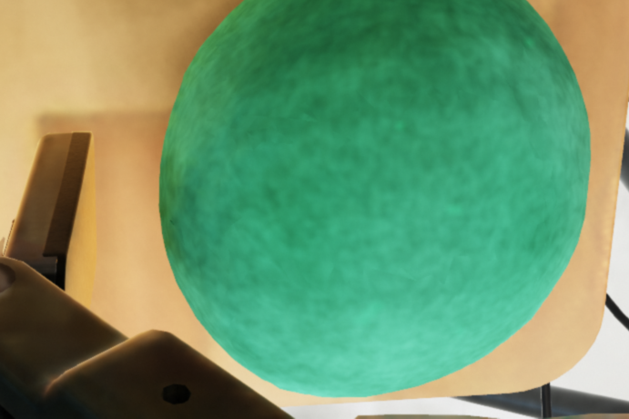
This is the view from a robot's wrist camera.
(1) Along the tool's pointing axis, how far past the tip is the surface at x=181, y=5, in centimeters? Reply in plain English.
Solution: Depth-wise, along the approach, the surface at x=181, y=5 lies in front of the fingers by 2.6 cm.
(2) Which direction, left or right, aligns the end effector with the surface at x=182, y=45? Reply in plain English.
Solution: Aligning the TCP with the surface at x=182, y=45 requires a shift to the left.
(3) Fingertips: closer than 10 cm to the surface at x=55, y=62?
Solution: yes
(4) what's the forward distance to the surface at x=182, y=45 from the fingertips along the gripper's axis
I need it in centimeters. Reply in plain English.
Solution: Along the tool axis, the surface at x=182, y=45 sits beyond the tool tip by 2.6 cm.
(5) What two moves in the plane at right angles to the fingers would put the TCP in line with the surface at x=181, y=5, in centimeters? Reply in plain English.
Solution: In the plane at right angles to the fingers, the tool must move to align with the surface at x=181, y=5 by 3.1 cm left and 1.5 cm up.
